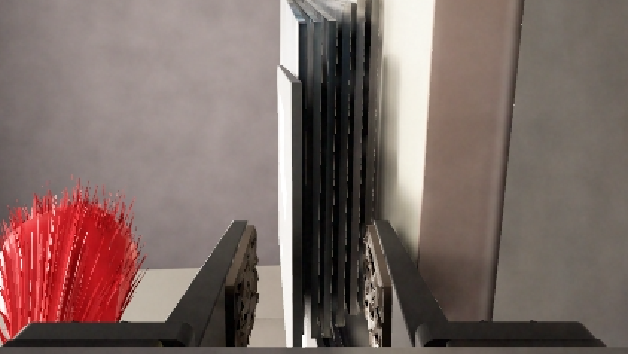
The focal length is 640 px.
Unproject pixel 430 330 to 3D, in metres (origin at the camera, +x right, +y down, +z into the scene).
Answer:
(0.018, 0.024, 0.099)

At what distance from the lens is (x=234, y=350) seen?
0.086 meters

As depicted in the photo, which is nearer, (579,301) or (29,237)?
(29,237)

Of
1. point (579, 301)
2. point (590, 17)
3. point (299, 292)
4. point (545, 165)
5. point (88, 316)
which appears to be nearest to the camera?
point (299, 292)

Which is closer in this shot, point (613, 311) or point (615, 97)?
point (615, 97)

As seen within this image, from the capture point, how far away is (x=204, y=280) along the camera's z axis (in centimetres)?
13.5

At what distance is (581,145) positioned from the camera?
0.466 metres

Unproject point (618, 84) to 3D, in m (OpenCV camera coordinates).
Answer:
(0.216, -0.066, 0.455)

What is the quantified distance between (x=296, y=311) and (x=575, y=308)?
0.391m

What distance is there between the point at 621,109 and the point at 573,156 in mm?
47

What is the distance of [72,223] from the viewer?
1.302 ft

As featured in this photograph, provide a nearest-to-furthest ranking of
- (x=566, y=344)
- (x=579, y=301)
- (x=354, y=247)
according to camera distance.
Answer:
(x=566, y=344) → (x=354, y=247) → (x=579, y=301)

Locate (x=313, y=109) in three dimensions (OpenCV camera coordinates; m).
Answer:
(0.000, -0.021, 0.197)

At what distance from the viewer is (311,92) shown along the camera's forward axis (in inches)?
7.86

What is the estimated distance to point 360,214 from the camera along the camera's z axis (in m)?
0.216

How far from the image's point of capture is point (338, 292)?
215 millimetres

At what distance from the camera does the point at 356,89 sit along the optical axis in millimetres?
198

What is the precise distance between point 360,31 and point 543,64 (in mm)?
293

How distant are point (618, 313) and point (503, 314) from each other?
0.095 metres

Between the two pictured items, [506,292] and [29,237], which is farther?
[506,292]

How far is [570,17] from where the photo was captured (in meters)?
0.437

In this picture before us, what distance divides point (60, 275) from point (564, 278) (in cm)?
36.4

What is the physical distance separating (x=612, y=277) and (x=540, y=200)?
93mm
